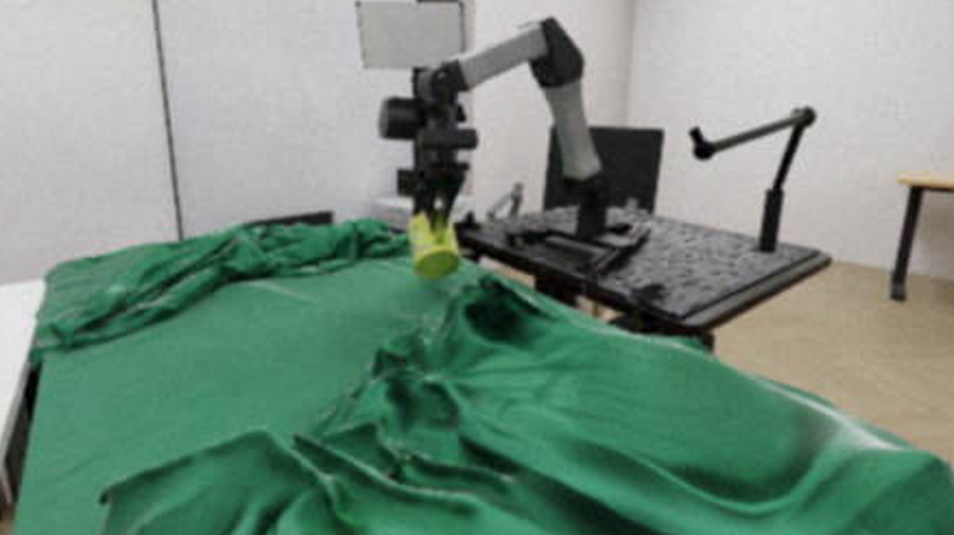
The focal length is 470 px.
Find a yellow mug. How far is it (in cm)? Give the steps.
Position in the image: (437, 263)
Edges: (410, 250), (456, 239)
Apparent size = √((456 − 410)² + (250 − 239)²) = 47 px
Actual size ≈ 8.4 cm
Distance = focal length × actual size / apparent size = 470 × 8.4 / 47 = 84.0 cm
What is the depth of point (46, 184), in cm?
148.5
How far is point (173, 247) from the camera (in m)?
0.99
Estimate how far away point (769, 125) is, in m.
0.75
